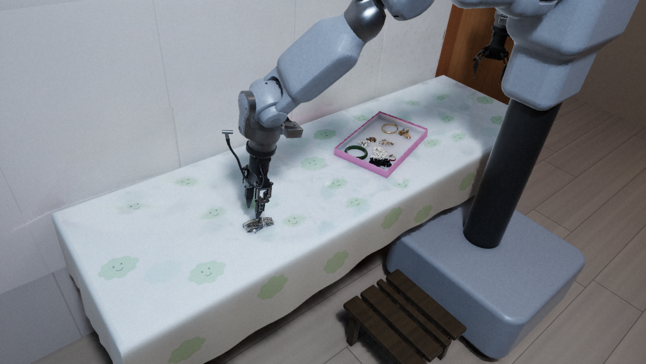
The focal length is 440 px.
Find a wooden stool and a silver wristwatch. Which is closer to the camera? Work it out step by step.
Wooden stool: pixel (393, 343), depth ~ 129.5 cm
Silver wristwatch: pixel (262, 221), depth ~ 115.2 cm
Comparison: 115.2 < 129.5
Answer: silver wristwatch
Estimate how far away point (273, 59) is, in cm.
135.4
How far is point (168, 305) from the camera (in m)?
0.952
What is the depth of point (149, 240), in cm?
109.5
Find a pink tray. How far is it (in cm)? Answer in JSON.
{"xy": [399, 151], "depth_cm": 147.5}
